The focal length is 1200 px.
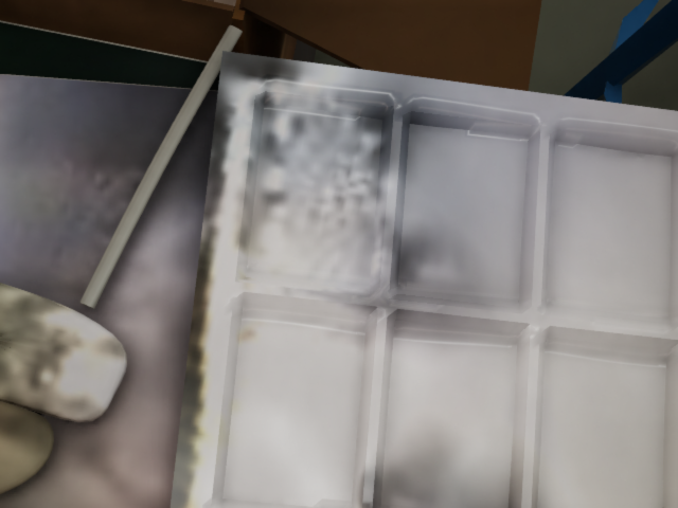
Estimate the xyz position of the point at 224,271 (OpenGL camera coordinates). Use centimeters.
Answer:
(-4.9, -0.7, -51.6)

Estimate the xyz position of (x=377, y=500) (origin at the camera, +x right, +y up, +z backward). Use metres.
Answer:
(0.016, -0.102, -0.497)

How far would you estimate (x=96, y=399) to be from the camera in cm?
50.5

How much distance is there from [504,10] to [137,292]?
0.870 feet

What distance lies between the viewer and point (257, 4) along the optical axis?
55.6 cm

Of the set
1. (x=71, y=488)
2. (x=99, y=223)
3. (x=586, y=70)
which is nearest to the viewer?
(x=71, y=488)

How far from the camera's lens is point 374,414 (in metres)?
0.503

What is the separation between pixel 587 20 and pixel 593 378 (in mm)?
965

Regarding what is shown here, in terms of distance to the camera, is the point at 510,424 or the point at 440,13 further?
the point at 440,13

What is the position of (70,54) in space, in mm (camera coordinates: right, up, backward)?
(-125, 93, -561)

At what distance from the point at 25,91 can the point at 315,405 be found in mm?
198

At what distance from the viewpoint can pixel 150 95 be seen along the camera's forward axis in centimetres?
55.5

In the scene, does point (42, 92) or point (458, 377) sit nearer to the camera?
point (458, 377)

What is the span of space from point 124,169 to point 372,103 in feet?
0.381

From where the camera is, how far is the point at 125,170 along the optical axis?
0.545 m

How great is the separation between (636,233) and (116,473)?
251 mm

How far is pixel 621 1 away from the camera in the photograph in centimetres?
142.0

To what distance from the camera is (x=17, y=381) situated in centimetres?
50.2

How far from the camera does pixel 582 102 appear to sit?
548mm

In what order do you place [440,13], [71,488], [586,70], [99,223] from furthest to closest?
[586,70] > [440,13] > [99,223] > [71,488]

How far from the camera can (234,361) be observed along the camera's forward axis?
511 millimetres

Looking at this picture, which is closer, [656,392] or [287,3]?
[656,392]

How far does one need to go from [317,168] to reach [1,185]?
0.465ft
